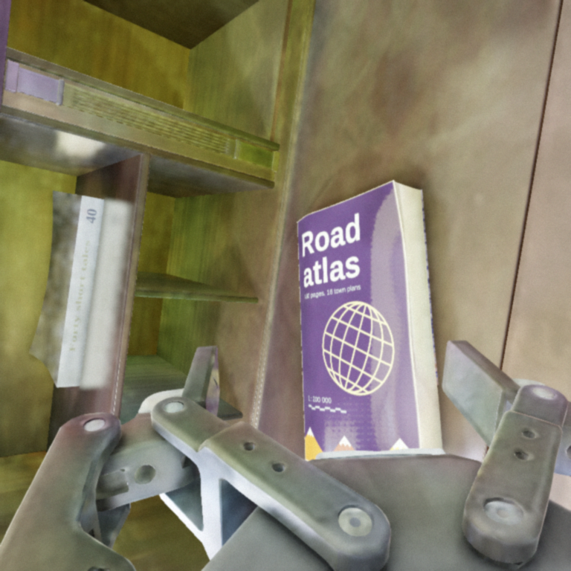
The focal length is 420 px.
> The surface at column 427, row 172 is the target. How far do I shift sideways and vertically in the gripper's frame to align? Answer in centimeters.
Right 9.0 cm and up 6.7 cm.
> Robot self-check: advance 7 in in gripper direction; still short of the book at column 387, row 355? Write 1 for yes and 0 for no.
0
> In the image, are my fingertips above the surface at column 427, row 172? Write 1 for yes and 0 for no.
0.
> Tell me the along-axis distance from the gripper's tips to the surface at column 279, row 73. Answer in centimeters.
31.0 cm.
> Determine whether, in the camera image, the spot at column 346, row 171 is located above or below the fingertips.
Above.
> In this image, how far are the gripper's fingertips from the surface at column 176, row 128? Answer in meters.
0.265 m.
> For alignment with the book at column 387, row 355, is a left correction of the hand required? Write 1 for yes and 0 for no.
0
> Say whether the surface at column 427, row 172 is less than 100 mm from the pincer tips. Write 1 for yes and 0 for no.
0
